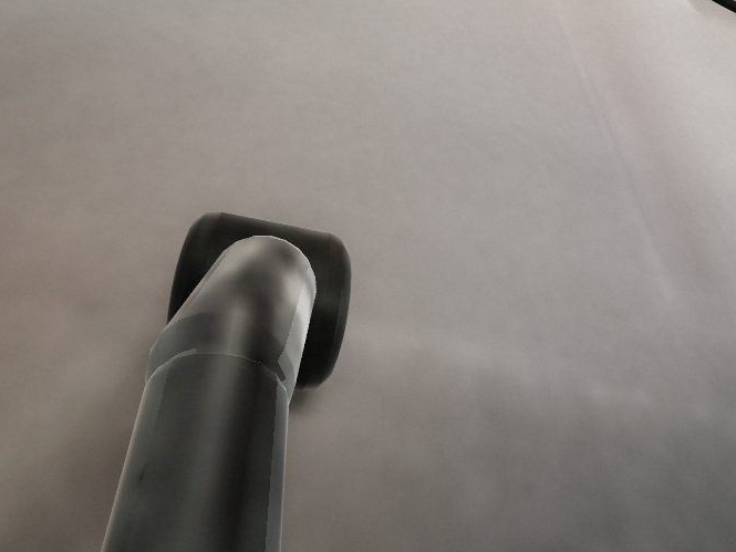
Prompt: Compute the norm of the vector from point 200,355 to point 310,362. [cm]
Response: ~6.5cm.

Prompt: What's the z-distance of point 217,481 from the camera, in cm?
Response: ~6.2cm.

Prompt: Please tell me the depth of point 179,261 as seen from the camera. [cm]
Response: ~13.1cm.

Prompt: At what distance from the camera does point 208,361 appear, in cm?
Response: ~7.2cm.

